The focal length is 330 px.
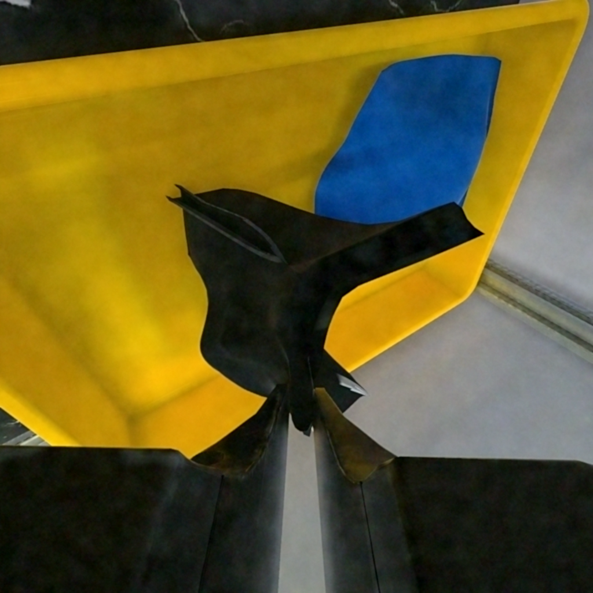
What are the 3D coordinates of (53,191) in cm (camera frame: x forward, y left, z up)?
(15.4, 11.5, 5.0)

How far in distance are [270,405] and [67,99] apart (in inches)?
4.37

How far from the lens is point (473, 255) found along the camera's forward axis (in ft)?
1.09

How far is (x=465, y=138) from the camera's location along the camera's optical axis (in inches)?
9.10

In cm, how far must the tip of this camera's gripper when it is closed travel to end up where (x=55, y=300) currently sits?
14.7

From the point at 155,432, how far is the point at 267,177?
0.694 feet

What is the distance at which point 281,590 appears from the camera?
21.8 centimetres

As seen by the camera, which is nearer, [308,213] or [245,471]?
[245,471]

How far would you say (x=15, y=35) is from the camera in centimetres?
12.3

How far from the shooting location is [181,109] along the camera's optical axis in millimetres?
164

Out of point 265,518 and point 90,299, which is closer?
point 265,518

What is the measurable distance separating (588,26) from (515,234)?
7.01 inches

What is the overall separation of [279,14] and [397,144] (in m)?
0.10

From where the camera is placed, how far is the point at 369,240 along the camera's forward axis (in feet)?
0.39

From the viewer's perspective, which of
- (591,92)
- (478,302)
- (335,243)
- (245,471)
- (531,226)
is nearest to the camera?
(245,471)

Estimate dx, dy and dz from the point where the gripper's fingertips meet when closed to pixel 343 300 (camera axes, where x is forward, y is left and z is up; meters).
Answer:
(0.202, -0.047, 0.033)

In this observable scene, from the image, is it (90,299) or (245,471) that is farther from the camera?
(90,299)

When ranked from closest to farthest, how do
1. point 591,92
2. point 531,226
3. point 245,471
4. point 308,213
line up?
point 245,471 → point 308,213 → point 591,92 → point 531,226

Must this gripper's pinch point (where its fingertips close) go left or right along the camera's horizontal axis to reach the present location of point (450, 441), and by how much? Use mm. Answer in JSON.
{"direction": "right", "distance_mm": 129}

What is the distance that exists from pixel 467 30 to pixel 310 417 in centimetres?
19.6

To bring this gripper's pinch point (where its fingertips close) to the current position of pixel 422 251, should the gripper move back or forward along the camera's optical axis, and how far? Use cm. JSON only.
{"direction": "back", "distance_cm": 1.9}

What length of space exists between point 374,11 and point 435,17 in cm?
6.6

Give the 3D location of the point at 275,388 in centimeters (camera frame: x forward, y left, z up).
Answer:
(13.2, 0.8, -3.7)

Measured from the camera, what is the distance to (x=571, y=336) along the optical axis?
307 millimetres

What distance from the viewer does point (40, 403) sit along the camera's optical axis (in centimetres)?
14.8

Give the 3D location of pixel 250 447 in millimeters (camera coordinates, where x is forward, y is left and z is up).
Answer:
(76, 11, -35)

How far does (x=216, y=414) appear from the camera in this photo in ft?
0.87
